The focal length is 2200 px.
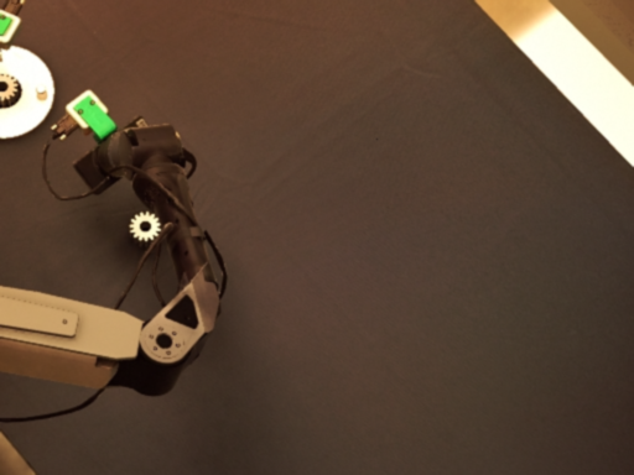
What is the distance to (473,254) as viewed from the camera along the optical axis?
9.729 feet

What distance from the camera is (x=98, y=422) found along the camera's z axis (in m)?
2.857

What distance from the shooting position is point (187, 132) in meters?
3.002

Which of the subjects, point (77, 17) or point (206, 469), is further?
point (77, 17)

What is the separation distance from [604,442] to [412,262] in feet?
1.146

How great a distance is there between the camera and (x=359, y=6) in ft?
10.112

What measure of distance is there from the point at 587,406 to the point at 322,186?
0.464 m

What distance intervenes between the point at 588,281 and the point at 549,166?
0.173m

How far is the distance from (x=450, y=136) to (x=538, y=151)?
123 mm

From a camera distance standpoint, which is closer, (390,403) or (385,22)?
(390,403)

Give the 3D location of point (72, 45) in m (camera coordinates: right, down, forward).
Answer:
(-0.338, -0.266, 3.038)

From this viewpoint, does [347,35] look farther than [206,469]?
Yes

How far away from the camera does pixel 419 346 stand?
2.916m

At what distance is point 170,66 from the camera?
303.5 centimetres

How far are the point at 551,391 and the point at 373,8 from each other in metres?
0.601

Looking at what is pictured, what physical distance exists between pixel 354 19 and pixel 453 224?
332mm

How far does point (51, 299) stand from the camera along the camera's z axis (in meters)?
2.461

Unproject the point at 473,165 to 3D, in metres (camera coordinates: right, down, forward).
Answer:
(0.214, -0.099, 3.010)

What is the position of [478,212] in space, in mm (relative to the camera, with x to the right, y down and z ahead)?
(220, -34, 2987)

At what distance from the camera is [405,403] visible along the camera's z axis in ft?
9.476

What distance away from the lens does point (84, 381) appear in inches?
97.76
